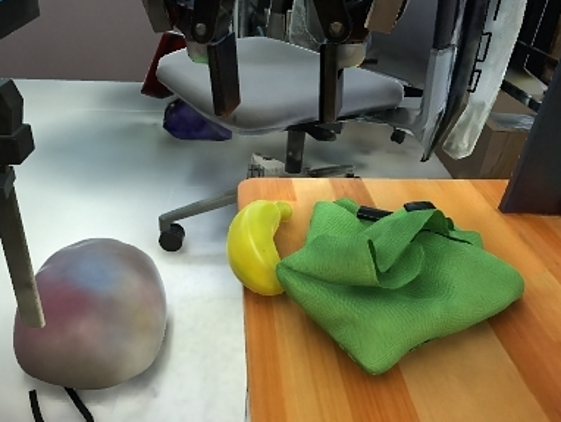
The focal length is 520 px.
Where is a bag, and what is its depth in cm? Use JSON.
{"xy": [91, 350], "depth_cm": 90.5}
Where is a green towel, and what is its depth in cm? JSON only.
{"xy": [445, 284], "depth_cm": 27.3}
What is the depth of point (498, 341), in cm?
27.8
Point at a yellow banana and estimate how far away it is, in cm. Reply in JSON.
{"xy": [251, 222], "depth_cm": 31.6}
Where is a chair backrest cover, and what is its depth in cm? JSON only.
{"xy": [510, 9], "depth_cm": 103.3}
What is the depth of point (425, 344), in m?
0.276
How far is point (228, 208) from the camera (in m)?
1.549
